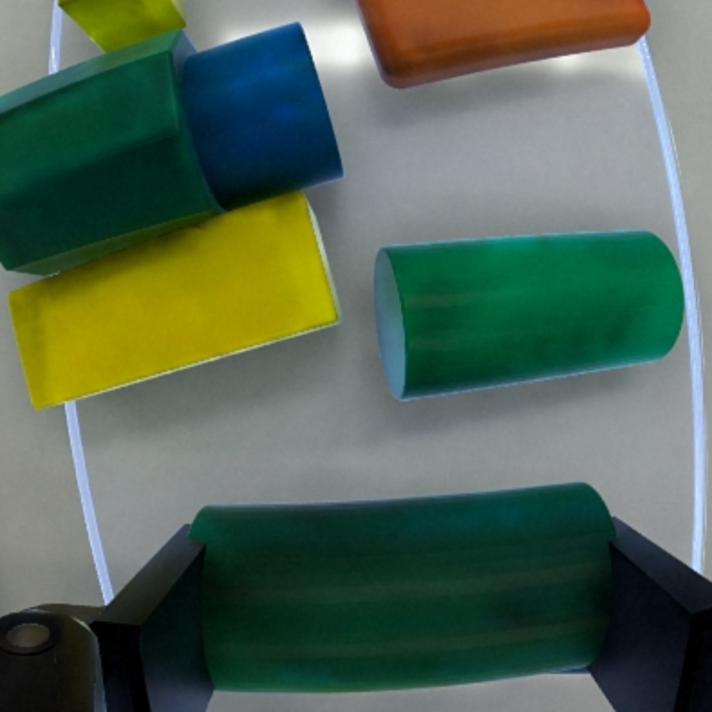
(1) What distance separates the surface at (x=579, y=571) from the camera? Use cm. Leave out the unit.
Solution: 6.9
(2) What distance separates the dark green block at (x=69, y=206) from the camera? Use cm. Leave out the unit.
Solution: 9.2
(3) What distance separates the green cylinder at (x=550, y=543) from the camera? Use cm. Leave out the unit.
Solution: 7.2
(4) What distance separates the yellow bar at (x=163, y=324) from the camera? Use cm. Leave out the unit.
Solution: 10.3
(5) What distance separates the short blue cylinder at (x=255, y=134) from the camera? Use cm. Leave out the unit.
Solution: 9.3
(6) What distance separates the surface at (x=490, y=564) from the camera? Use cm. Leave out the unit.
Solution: 7.0
